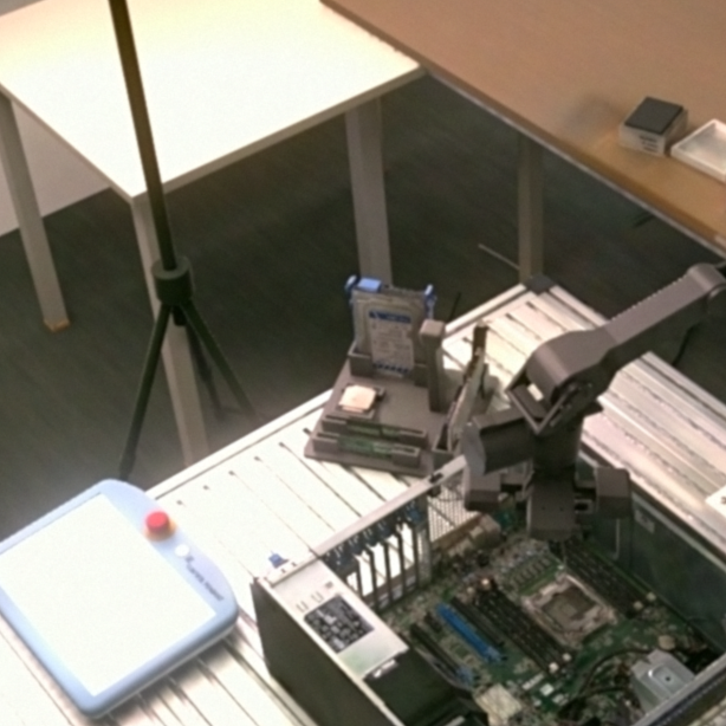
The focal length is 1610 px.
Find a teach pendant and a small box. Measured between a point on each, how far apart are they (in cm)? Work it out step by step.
Teach pendant: at (54, 584), depth ≈ 193.2 cm
Small box: at (650, 130), depth ≈ 275.4 cm
Difference in the image plane ≈ 103.1 cm
Depth difference = 275.4 - 193.2 = 82.2 cm
Straight-line distance = √(difference in the image plane² + depth difference²) = √(103.1² + 82.2²) = 131.9 cm
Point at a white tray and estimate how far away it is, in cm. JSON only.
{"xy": [714, 151], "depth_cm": 276.7}
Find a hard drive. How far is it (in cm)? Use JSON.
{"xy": [386, 317], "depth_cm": 216.5}
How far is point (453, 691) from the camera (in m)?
1.645
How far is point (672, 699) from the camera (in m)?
1.626
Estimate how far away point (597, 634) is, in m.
1.878
